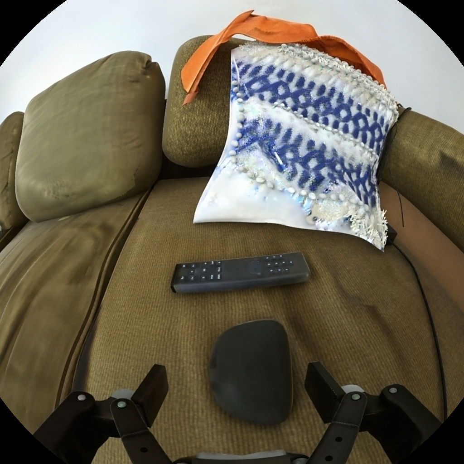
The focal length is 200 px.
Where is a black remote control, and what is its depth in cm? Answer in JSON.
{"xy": [234, 279], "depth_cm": 23.2}
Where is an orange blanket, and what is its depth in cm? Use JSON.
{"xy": [269, 28], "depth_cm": 23.6}
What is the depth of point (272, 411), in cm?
9.8
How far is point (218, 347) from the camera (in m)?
0.14
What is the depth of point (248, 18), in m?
0.22
